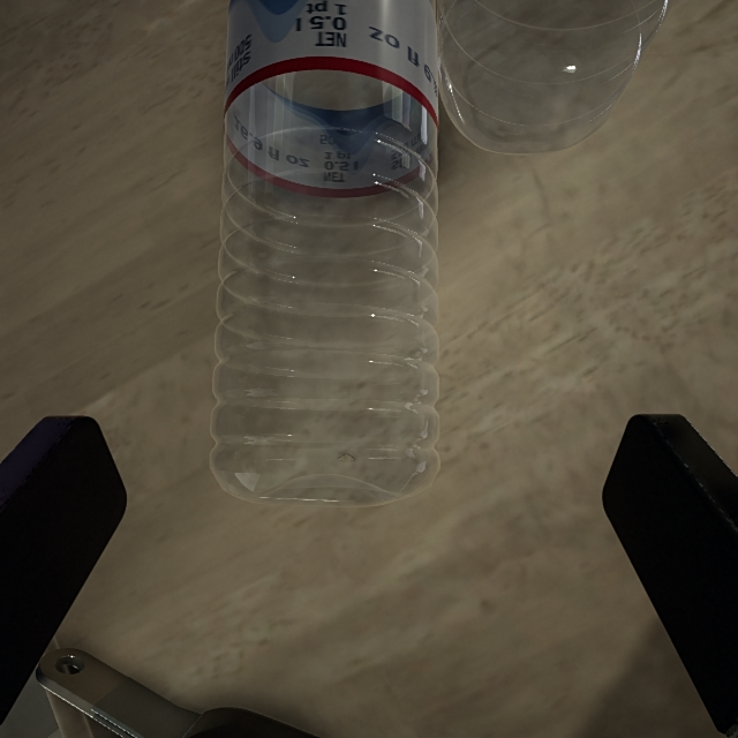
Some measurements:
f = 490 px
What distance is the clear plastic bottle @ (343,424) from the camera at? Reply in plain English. I'd estimate 10.6 cm.
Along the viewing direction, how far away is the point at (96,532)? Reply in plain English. Maybe 7.7 cm.
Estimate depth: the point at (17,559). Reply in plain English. Close to 6.0 cm.
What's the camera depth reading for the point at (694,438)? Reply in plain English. Somewhere near 7.0 cm.
